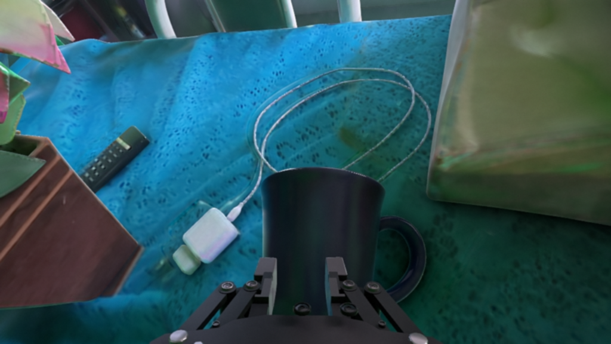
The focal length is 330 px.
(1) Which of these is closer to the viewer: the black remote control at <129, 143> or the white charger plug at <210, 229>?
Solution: white charger plug
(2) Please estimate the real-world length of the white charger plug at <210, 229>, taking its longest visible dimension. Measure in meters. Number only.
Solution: 0.060
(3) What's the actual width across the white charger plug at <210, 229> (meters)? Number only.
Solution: 0.038
